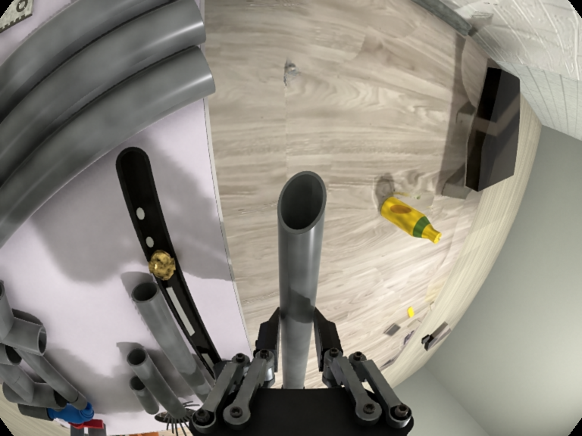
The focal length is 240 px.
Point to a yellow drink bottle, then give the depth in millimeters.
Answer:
(396, 213), 539 millimeters

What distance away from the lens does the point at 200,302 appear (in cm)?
18.0

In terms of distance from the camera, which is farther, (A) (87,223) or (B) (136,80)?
(A) (87,223)

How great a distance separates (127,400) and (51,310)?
0.600ft

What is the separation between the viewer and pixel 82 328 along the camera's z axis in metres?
0.138

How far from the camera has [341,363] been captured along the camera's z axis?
101 millimetres

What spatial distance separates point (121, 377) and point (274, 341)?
0.209 meters

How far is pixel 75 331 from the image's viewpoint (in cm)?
13.6

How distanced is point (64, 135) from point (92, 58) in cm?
3.7

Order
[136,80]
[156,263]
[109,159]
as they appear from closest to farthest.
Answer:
[136,80] < [109,159] < [156,263]

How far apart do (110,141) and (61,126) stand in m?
0.031

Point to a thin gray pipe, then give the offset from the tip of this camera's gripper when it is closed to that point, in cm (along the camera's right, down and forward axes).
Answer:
(83, 399), offset (-25.6, 14.8, -2.7)

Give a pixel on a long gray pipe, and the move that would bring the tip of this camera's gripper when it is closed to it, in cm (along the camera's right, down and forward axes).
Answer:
(301, 254), offset (0.2, -5.2, -5.1)

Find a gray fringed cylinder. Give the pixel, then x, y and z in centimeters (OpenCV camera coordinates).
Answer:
(164, 392), at (-12.9, 17.8, 18.0)

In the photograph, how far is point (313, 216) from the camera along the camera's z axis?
0.146 meters

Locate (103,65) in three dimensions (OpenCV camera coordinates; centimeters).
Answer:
(-8.0, -6.5, 6.7)

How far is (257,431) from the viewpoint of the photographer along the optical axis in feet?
0.223

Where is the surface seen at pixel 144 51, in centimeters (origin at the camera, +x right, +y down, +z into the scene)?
(-6.4, -7.2, 7.5)

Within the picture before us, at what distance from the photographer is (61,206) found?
0.102 m

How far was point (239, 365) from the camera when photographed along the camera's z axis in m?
0.102

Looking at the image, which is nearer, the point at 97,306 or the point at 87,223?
the point at 87,223
